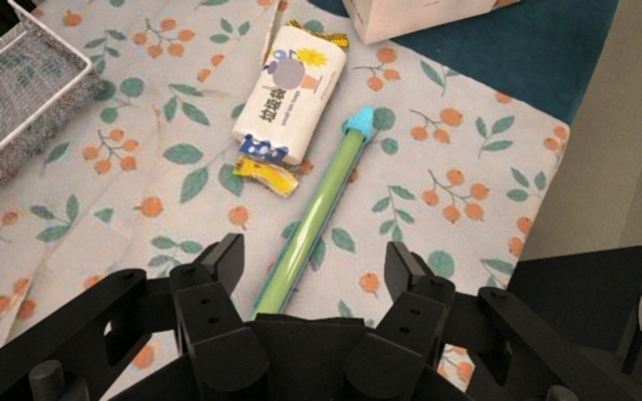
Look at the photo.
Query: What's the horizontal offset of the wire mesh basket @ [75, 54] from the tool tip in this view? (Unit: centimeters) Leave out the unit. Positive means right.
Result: -29.0
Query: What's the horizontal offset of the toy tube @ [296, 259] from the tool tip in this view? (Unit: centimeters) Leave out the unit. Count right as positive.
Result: -2.3
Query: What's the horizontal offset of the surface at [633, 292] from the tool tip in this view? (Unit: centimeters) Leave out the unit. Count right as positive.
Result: 35.1
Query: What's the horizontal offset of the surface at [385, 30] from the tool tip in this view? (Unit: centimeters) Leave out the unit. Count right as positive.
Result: 8.7
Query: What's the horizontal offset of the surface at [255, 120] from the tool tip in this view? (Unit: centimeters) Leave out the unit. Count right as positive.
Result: -7.4
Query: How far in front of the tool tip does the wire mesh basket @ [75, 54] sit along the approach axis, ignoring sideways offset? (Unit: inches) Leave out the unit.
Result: 9.4
